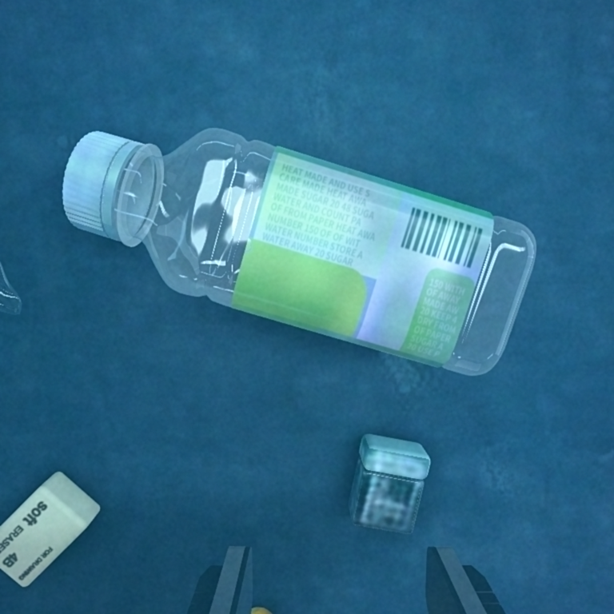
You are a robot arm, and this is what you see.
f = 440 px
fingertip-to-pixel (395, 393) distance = 0.083 m.
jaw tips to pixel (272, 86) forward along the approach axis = 0.066 m.
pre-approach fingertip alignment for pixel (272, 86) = Left: 0.025 m, up: 0.169 m.
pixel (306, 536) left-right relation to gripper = Left.
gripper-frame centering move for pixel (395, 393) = Right: 0.029 m, up: 0.038 m.
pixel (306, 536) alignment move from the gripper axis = Left: 0.010 m, down: 0.030 m.
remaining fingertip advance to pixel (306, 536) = 0.067 m.
